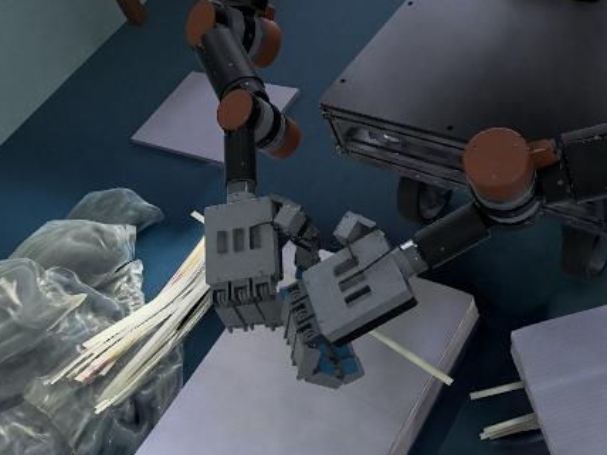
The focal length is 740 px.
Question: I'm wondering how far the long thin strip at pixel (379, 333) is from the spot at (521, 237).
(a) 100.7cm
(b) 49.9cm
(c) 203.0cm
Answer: b

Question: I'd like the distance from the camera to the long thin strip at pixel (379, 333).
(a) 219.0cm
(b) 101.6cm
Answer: b

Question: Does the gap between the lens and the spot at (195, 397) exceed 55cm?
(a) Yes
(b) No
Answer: a

